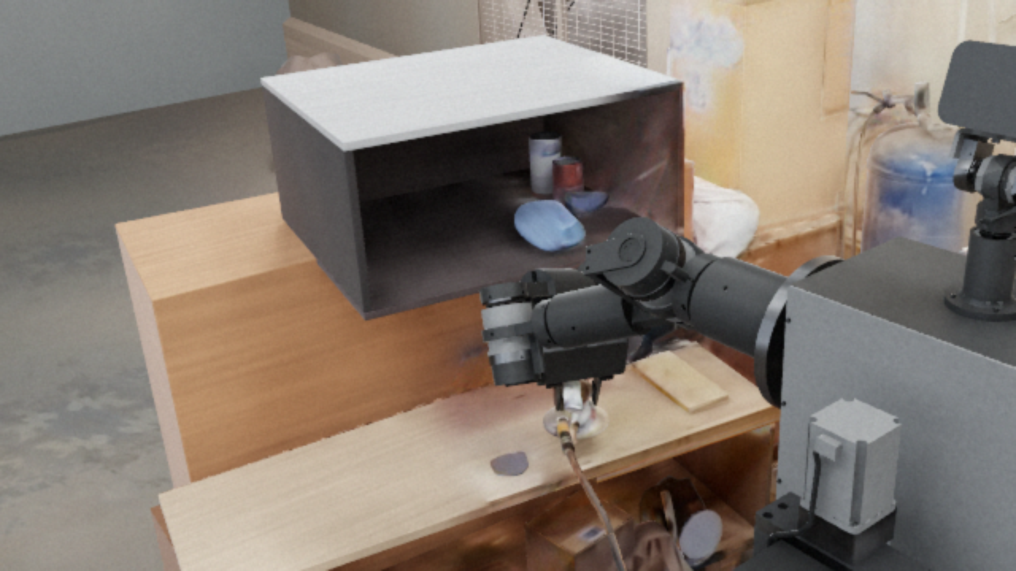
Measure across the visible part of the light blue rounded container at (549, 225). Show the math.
True size ≈ 12.7 cm
Edges: (514, 225), (582, 225)
Size in pixels = 582 - 514 = 68 px
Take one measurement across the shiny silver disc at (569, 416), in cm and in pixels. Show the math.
True size ≈ 9.5 cm
Edges: (548, 432), (590, 401)
Size in pixels = √((590 - 548)² + (432 - 401)²) = 52 px
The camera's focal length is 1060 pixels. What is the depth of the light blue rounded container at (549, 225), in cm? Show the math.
Depth = focal length × true size / size in pixels = 1060 × 12.7 / 68 = 198.0 cm
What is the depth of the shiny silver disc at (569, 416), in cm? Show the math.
Depth = focal length × true size / size in pixels = 1060 × 9.5 / 52 = 193.7 cm
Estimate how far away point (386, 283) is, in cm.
183.3
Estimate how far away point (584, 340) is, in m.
1.357
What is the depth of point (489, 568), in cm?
223.9
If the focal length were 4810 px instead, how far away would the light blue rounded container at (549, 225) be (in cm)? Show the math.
Depth = focal length × true size / size in pixels = 4810 × 12.7 / 68 = 898.3 cm
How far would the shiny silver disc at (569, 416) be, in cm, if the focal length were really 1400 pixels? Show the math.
Depth = focal length × true size / size in pixels = 1400 × 9.5 / 52 = 255.8 cm
